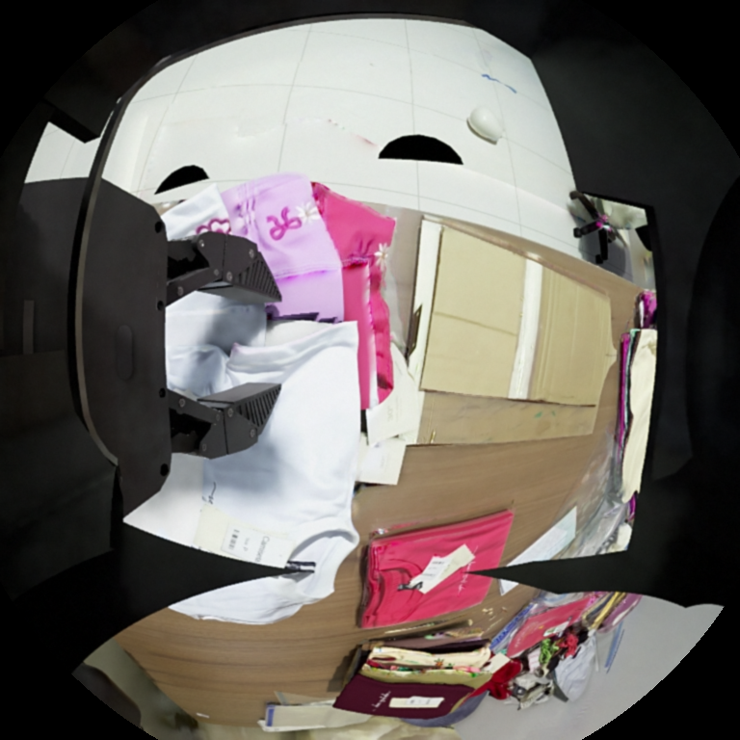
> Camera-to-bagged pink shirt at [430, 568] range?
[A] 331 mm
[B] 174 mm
[A] 331 mm
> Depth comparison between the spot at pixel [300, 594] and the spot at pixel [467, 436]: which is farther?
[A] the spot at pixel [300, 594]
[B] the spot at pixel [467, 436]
[B] the spot at pixel [467, 436]
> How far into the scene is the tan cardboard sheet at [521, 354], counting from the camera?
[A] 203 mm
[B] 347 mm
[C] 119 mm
[B] 347 mm
